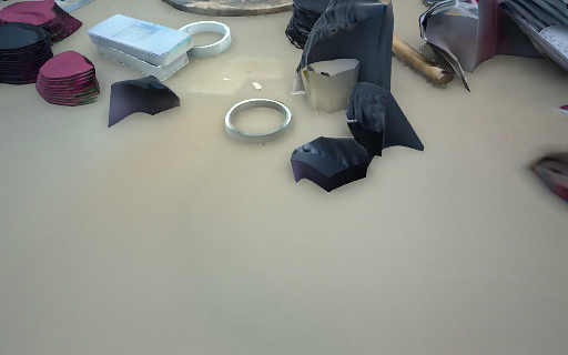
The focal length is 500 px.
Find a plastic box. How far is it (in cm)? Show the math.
Location: (145, 42)
Opposite edges: (86, 31), (188, 61)
Span in pixels = √((188 − 86)² + (61 − 31)²) = 106 px
Physical span ≈ 17.1 cm
Depth = focal length × physical span / span in pixels = 500 × 17.1 / 106 = 80.7 cm
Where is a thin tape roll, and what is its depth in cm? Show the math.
Location: (241, 105)
Opposite edges: (225, 120), (290, 120)
Span in pixels = 290 − 225 = 65 px
Physical span ≈ 8.6 cm
Depth = focal length × physical span / span in pixels = 500 × 8.6 / 65 = 66.2 cm
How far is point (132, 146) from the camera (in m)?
0.65
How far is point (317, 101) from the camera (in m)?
0.68
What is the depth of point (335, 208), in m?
0.56
